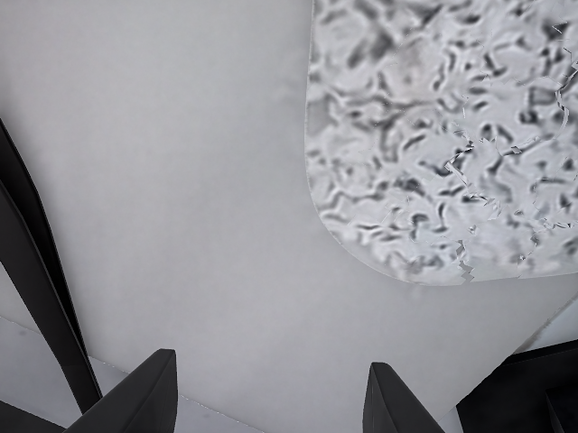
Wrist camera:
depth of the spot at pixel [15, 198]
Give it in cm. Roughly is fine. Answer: The spot at pixel [15, 198] sits about 15 cm away.
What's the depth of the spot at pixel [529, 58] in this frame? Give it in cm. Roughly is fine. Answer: That's 12 cm.
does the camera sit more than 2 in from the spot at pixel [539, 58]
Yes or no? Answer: Yes.
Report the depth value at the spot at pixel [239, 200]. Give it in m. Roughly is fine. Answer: Depth: 0.15 m.
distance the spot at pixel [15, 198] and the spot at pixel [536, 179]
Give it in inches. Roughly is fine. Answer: Straight line: 5 in.
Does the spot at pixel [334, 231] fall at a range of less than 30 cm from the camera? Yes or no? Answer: Yes.
